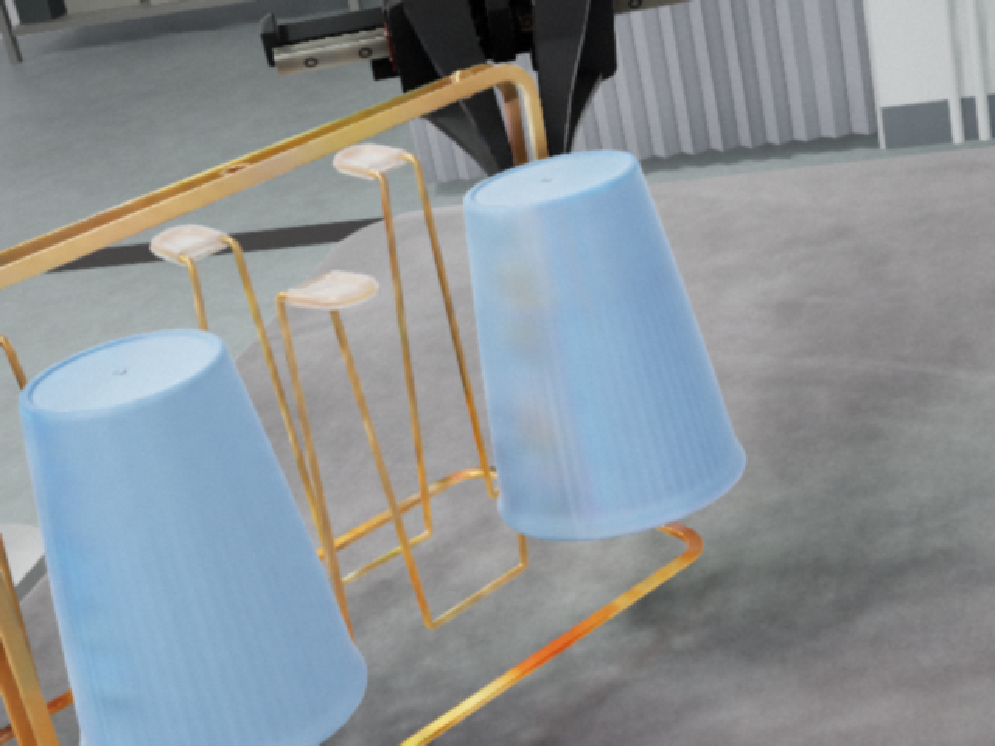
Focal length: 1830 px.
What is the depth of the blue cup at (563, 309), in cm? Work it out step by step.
True size ≈ 12.3 cm
Endpoints: (516, 166), (638, 532)
Size in the image = √((638 − 516)² + (532 − 166)²) = 386 px
Depth = focal length × true size / size in the image = 1830 × 12.3 / 386 = 58.3 cm
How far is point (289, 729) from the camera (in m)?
0.490
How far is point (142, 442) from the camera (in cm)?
46.2
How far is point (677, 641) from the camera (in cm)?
62.5
